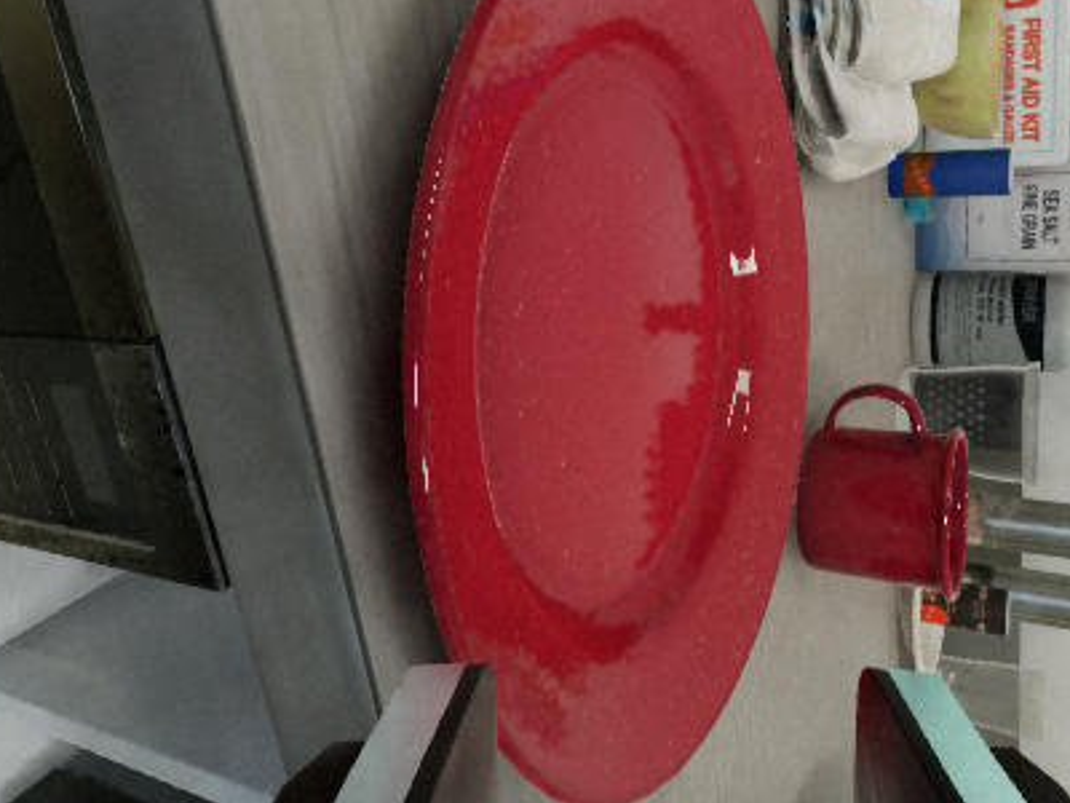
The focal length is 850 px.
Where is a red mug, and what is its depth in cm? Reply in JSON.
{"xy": [868, 507], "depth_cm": 43.7}
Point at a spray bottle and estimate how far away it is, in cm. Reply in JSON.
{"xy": [1012, 303], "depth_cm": 76.5}
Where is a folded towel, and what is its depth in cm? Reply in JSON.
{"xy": [860, 124], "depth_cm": 40.1}
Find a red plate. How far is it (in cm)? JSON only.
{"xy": [568, 177], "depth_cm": 23.7}
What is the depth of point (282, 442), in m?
0.166
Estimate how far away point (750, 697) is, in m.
0.400
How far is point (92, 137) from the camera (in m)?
0.239
